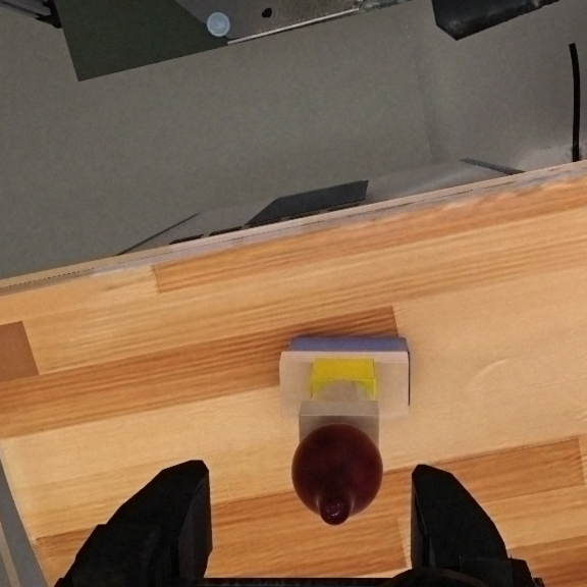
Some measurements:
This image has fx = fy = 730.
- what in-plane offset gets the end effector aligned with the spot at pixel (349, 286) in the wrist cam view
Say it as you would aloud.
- Right by one centimetre, up by two centimetres
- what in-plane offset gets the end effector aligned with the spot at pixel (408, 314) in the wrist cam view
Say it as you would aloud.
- Right by four centimetres, up by zero centimetres
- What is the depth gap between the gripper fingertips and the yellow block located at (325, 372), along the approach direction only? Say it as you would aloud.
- Thirteen centimetres
